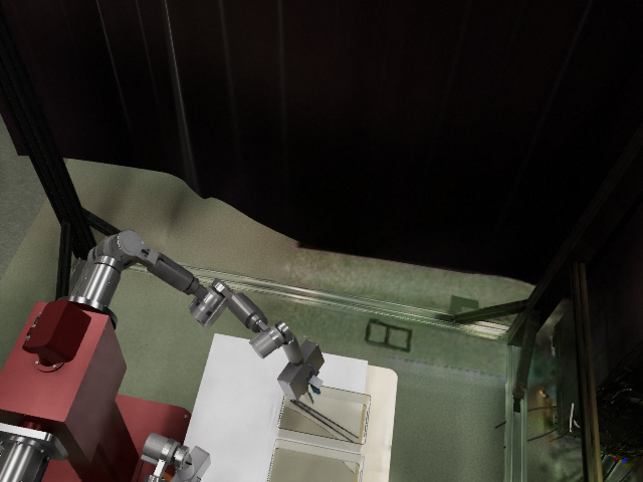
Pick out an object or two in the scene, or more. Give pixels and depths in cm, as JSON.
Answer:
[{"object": "smoky plastic basket", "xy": [331, 399], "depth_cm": 201.2}]

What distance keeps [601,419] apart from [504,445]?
39.0 cm

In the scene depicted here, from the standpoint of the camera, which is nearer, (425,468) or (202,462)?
(202,462)

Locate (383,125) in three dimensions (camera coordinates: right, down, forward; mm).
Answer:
(230, -431, 2423)

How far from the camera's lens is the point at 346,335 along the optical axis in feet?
9.438

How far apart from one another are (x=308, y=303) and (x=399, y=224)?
545 millimetres

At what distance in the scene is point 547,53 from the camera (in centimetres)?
204.4

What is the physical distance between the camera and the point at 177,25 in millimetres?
2432

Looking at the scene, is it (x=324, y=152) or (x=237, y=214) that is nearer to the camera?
(x=324, y=152)

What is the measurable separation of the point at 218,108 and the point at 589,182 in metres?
1.527

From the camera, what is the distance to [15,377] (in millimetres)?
1419

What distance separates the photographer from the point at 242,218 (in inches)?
126.83

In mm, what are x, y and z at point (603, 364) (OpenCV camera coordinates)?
(984, 430, 2278)

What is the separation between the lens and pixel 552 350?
2921 mm

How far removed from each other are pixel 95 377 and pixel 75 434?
0.132 meters

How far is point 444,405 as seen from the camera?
272.0cm

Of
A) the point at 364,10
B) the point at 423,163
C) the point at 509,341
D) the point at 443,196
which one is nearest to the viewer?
the point at 364,10

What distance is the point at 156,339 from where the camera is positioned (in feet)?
9.140
